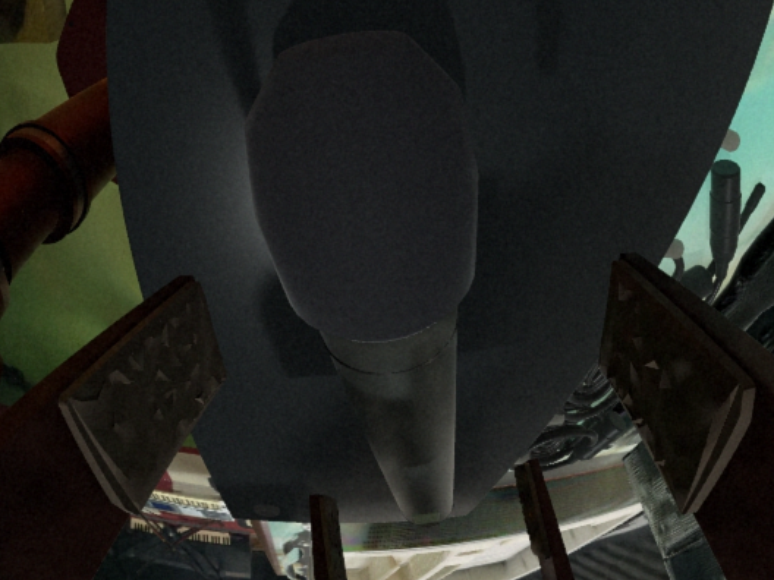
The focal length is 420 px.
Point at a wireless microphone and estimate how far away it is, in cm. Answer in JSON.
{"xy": [403, 227], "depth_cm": 7.6}
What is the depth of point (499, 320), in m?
0.17
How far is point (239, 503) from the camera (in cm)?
27.0
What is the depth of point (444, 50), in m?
0.10
